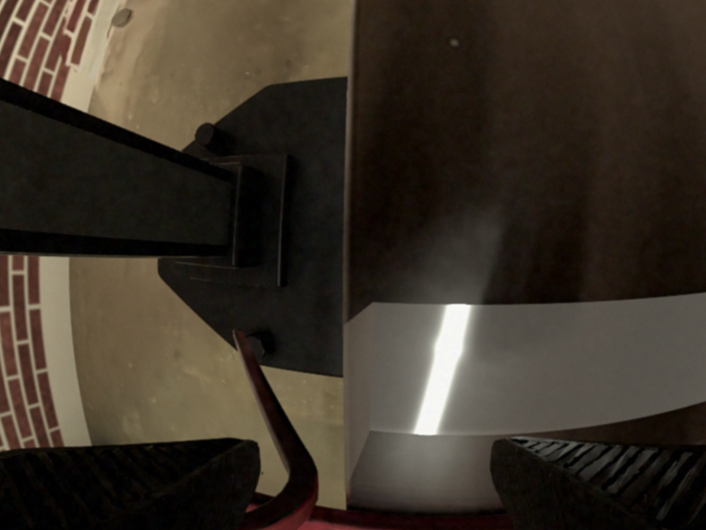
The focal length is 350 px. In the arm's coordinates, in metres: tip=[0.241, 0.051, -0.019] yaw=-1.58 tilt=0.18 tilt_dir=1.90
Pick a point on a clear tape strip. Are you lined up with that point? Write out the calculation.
Clear tape strip: pixel (400, 343)
Going straight down, the gripper lands at: (396, 389)
Error right in the image: about 0.002 m
Error up in the image: about 0.017 m
Image right, in the arm's axes = (cos(yaw), sin(yaw)) = (cos(-1.58), sin(-1.58)) = (-0.009, -1.000)
Image up, in the arm's axes = (-sin(yaw), cos(yaw)) = (1.000, -0.009)
Move = error right * image right + error up * image up = 0.002 * (-0.009, -1.000) + 0.017 * (1.000, -0.009) = (0.017, -0.002) m
Target = tip + move = (0.241, 0.051) + (0.017, -0.002) = (0.258, 0.049) m
Distance to move = sqrt(0.017^2 + (-0.002)^2) = 0.017 m
Lined up (within 0.02 m)? 0.017 < 0.02, so yes
